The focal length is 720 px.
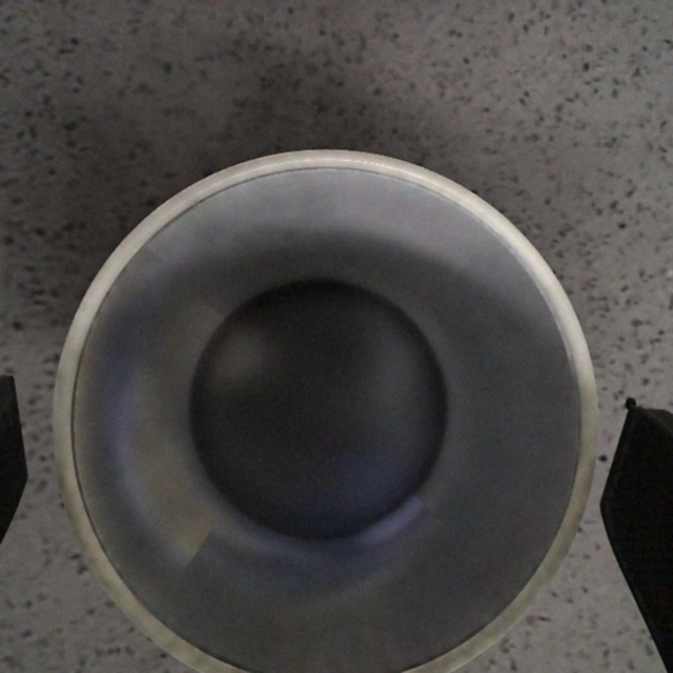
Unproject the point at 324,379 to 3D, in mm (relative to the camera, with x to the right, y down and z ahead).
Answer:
(-3, 12, 199)

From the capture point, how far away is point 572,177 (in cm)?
21.2

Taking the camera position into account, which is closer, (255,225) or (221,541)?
(255,225)

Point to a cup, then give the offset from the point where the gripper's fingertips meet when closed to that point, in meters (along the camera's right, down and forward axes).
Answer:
(410,380), offset (0.023, -0.005, 0.080)

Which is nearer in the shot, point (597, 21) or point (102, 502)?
point (102, 502)

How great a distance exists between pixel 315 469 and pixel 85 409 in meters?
0.097

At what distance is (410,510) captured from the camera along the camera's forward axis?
186 millimetres

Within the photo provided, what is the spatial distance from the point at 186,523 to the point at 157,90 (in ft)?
0.417

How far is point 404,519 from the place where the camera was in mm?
182

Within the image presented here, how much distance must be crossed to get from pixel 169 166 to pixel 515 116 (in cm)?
10.2

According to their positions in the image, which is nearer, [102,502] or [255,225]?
[102,502]

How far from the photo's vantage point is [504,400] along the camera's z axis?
14.5 centimetres

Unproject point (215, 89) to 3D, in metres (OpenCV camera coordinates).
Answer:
(-0.035, -0.072, 0.209)

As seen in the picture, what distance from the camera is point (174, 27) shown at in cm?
21.0

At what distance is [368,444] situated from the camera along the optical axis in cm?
19.8

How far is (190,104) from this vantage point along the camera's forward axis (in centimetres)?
20.9

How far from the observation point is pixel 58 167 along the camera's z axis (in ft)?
0.674

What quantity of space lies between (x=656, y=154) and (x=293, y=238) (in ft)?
0.415
